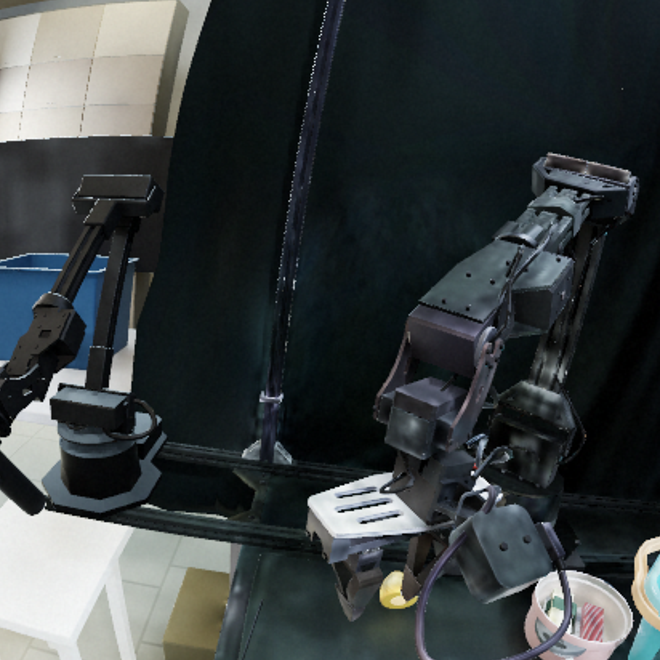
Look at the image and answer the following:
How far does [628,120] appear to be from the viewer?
1.988 ft

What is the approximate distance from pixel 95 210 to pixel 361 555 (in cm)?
45.8

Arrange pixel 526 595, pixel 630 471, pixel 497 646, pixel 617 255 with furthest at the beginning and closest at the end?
pixel 630 471 > pixel 617 255 > pixel 526 595 > pixel 497 646

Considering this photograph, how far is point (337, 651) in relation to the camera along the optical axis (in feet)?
1.34

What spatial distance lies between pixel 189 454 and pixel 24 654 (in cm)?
95.7

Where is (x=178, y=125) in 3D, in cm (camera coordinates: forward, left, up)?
(69.4, 22.2, 30.6)

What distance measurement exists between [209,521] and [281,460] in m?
0.17

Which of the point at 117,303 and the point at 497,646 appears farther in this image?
the point at 117,303

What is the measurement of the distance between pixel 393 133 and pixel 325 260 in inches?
7.36

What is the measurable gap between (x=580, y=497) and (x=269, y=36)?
0.85 m

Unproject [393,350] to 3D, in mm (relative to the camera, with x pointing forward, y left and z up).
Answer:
(699, -87, -27)

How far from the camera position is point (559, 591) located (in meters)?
0.47

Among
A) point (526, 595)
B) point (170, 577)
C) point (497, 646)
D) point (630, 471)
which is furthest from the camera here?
point (170, 577)

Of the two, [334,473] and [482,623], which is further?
[334,473]

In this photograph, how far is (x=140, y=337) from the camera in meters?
0.78

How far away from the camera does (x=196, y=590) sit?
979 millimetres

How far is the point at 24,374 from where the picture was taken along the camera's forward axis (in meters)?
0.40

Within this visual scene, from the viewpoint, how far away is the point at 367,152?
2.063 ft

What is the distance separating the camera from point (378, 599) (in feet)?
1.60

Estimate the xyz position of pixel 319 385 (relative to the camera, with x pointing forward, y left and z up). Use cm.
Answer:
(71.0, 1.5, -7.7)

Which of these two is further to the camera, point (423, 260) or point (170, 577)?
point (170, 577)

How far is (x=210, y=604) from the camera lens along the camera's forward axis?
3.093 feet

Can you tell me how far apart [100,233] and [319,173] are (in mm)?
286
